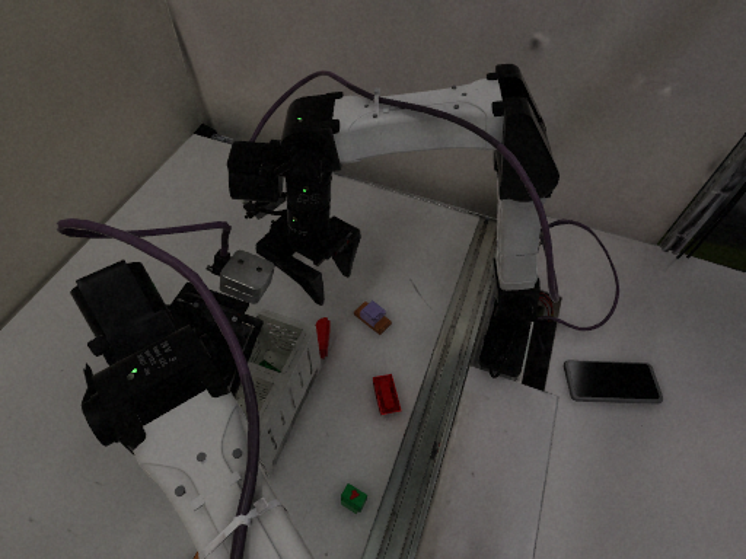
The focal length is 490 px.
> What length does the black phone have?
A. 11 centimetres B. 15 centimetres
B. 15 centimetres
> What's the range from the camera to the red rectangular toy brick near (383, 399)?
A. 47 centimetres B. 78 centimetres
B. 78 centimetres
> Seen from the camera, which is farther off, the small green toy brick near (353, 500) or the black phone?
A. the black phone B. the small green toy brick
A. the black phone
